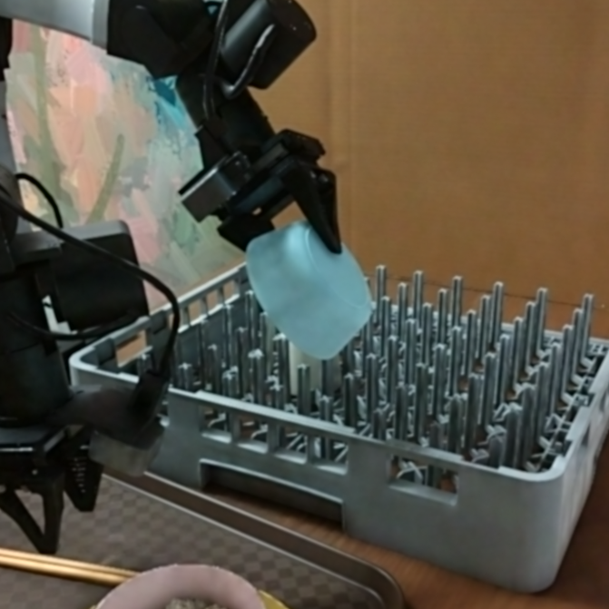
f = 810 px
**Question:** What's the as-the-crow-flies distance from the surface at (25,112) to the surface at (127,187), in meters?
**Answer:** ~0.28 meters

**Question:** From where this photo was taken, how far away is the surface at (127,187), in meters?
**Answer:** ~1.59 meters

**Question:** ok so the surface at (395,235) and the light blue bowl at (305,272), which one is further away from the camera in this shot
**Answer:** The surface at (395,235)

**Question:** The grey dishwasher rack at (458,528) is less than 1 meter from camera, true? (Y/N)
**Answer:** Y

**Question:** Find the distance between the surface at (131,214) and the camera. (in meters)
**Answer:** ~1.61 meters

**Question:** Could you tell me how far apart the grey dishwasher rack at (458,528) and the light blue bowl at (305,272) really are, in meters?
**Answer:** ~0.24 meters

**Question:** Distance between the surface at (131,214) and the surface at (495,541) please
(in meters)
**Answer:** ~1.15 meters

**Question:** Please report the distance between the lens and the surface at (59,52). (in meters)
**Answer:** ~1.57 meters

